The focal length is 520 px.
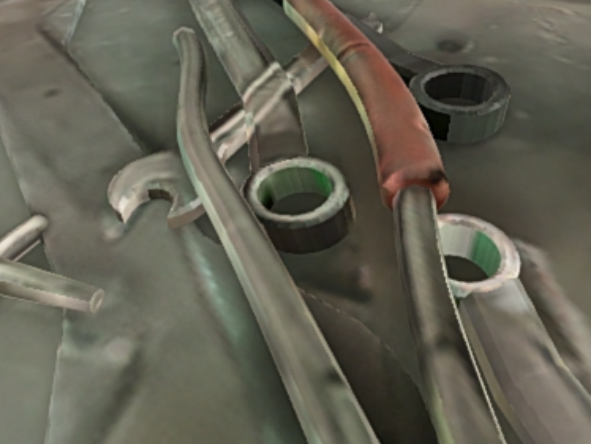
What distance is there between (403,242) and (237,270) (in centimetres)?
2.7

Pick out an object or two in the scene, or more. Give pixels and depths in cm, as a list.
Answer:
- long ring spanner (274, 161): 10.9 cm

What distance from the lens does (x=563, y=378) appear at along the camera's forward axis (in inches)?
3.07

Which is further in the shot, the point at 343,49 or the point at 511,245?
the point at 343,49

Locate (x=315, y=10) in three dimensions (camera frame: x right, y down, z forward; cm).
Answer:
(0.6, -6.0, 14.1)

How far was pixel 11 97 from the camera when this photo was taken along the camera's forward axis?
0.144 metres

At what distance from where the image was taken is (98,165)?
12.1 centimetres

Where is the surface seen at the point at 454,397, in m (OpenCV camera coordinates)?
(0.020, 0.021, 0.067)

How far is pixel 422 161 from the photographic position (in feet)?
0.300

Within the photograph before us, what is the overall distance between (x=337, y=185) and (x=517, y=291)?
1.45 inches

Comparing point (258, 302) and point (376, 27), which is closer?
point (258, 302)

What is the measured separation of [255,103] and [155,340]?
0.200 feet

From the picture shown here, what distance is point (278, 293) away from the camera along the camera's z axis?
7.9 cm

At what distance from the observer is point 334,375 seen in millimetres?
71

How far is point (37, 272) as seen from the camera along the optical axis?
0.279 ft

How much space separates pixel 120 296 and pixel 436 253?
5.5cm

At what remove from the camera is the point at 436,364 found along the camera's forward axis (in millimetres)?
71

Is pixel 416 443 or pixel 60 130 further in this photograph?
pixel 60 130
